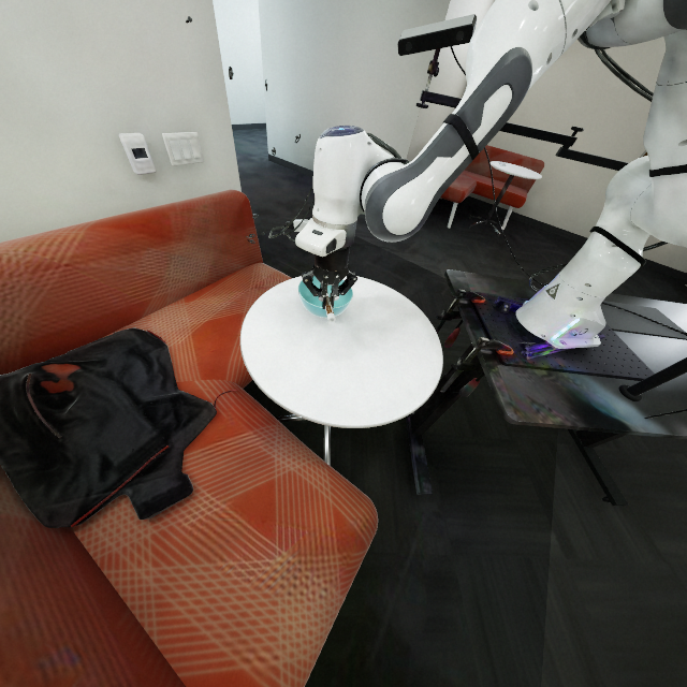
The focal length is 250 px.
In camera coordinates, the dark jacket located at [77, 429] has a depth of 64 cm.
A string stretched from the dark jacket located at [77, 429] to the spot at pixel [600, 421] would measure 128 cm.
How much farther the spot at pixel [427, 417] is than the spot at pixel [600, 421] from the camera: 52 cm.
As the crow flies, the spot at pixel [1, 53] to the spot at pixel [102, 375] is 91 cm.
Looking at the spot at pixel [590, 376] and the spot at pixel [102, 375], what sits nearer the lens is the spot at pixel [590, 376].
